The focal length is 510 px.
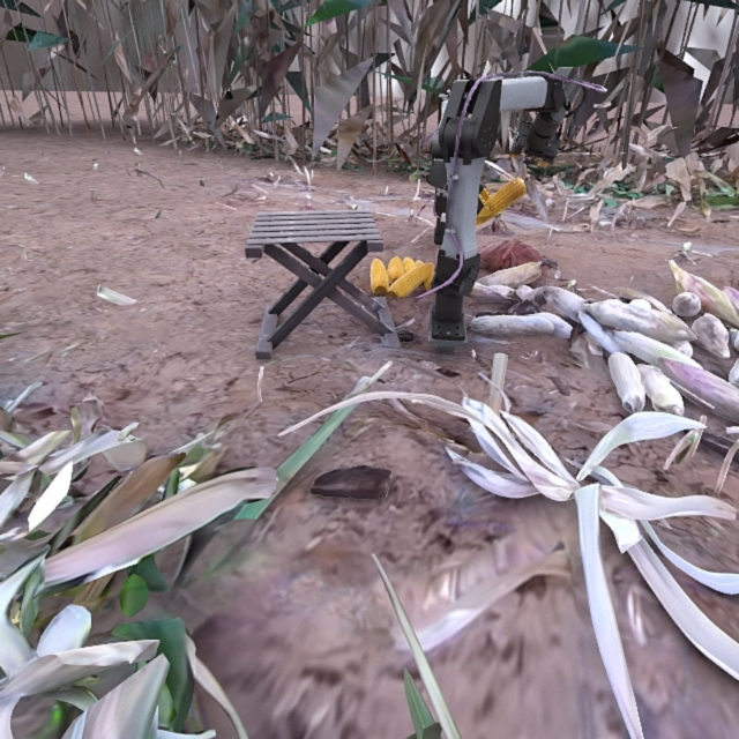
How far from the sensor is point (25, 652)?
455 mm

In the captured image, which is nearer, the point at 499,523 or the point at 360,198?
the point at 499,523

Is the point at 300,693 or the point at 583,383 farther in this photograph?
the point at 583,383

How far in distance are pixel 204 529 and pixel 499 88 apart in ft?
2.865

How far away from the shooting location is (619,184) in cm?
257.7

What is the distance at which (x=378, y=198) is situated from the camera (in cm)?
273.6

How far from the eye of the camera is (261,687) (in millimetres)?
524

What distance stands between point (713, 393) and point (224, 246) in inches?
61.61

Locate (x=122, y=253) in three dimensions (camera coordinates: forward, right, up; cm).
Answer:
(178.8, -86.5, 40.7)

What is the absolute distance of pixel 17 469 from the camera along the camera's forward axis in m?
0.618

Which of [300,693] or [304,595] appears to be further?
[304,595]

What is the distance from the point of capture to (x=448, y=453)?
774 mm

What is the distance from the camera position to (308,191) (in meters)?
2.931

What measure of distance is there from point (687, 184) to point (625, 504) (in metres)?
2.378

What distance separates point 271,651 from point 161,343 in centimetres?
82.4

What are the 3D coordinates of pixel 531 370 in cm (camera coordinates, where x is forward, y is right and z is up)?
(108.5, 34.6, -0.1)

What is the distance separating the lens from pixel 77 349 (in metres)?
1.160
